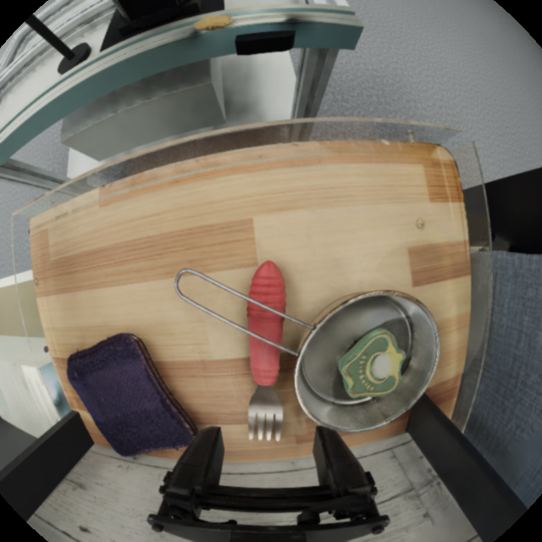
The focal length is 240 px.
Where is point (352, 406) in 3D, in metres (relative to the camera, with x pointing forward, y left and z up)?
(0.153, -0.060, -0.100)

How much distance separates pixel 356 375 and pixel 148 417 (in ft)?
0.511

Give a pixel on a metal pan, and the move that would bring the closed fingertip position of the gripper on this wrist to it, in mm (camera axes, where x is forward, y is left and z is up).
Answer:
(312, 387), offset (37, -30, 17)

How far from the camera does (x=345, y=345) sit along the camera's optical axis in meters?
0.151

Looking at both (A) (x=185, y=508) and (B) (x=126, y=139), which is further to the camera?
(B) (x=126, y=139)

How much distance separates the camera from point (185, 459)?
0.085 metres

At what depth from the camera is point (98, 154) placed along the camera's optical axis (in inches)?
16.44

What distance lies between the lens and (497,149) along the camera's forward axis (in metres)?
0.618

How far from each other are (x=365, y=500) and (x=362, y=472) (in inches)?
0.65

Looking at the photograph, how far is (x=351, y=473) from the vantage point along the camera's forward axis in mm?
76

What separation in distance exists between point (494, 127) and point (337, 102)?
31.66 inches

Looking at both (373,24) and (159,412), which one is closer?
(159,412)

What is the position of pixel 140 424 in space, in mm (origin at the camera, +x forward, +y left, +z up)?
(147, 105, -124)

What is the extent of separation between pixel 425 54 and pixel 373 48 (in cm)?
28.5

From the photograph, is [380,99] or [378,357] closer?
[378,357]

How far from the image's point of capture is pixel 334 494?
0.070 m

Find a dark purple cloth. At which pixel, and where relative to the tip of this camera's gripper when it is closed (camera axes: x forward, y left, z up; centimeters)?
[124,385], offset (2.9, 10.9, 1.2)

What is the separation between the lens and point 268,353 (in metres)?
0.137

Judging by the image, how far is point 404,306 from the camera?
0.143 metres
